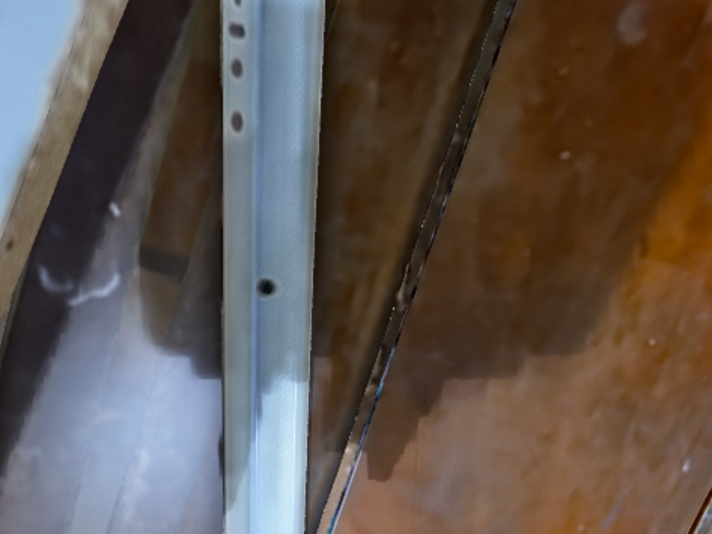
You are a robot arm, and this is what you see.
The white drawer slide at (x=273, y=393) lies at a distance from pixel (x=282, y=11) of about 0.116m.
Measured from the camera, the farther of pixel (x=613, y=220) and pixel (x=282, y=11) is pixel (x=613, y=220).
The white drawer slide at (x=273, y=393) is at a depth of 0.167m.
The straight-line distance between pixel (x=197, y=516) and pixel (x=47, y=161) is 0.144m.
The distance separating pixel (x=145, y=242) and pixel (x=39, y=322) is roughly 0.045m.
